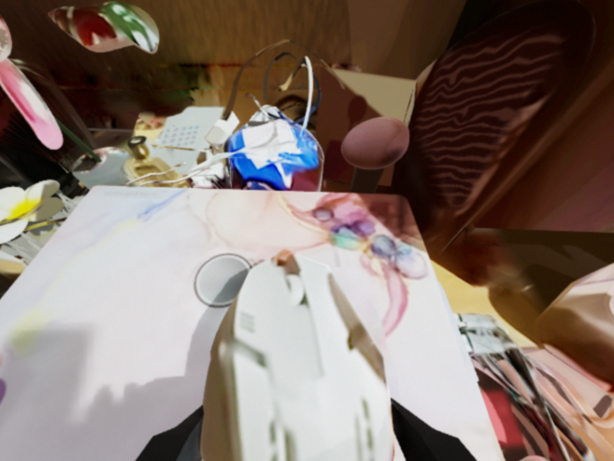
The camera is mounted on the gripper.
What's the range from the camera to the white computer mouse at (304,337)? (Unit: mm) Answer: Looks like 98 mm.
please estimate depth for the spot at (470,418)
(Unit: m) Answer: It's 0.133 m away.
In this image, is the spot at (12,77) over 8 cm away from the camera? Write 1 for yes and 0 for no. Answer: 1
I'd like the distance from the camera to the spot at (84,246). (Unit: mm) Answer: It's about 189 mm away.
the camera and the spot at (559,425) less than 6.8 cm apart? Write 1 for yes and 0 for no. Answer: 0
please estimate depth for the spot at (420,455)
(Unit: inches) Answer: The depth is 3.0 in.
